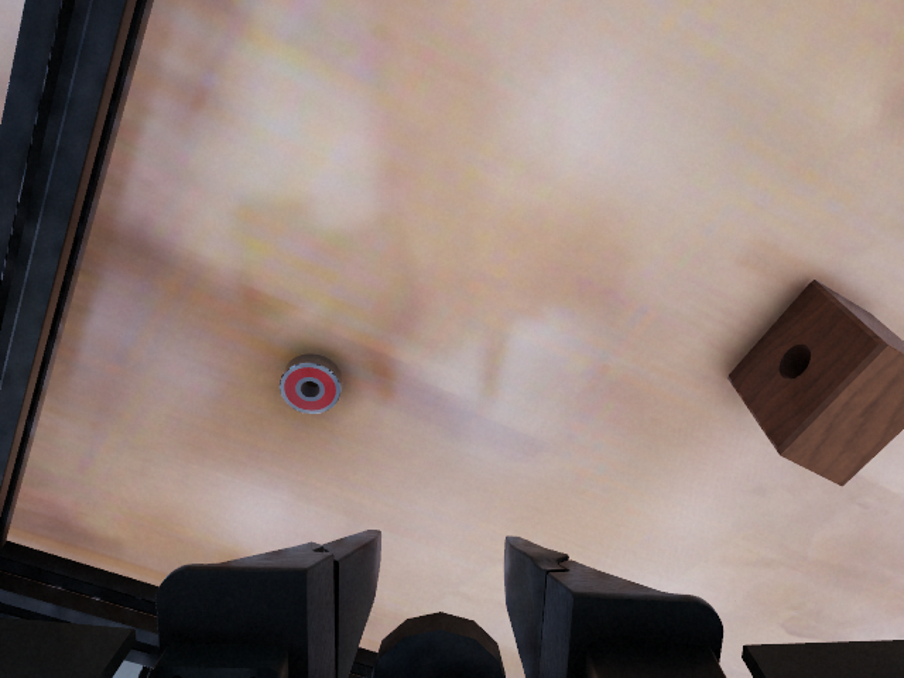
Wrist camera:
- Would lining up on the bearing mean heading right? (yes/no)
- no
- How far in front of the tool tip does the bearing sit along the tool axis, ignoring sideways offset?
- 0.8 inches
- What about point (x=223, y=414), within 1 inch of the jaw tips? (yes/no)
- no
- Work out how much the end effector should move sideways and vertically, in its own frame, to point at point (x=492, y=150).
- 0.5 inches to the right, 4.4 inches up
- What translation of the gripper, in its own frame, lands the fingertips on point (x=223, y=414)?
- 2.8 inches to the left, 1.1 inches up, 1.2 inches forward
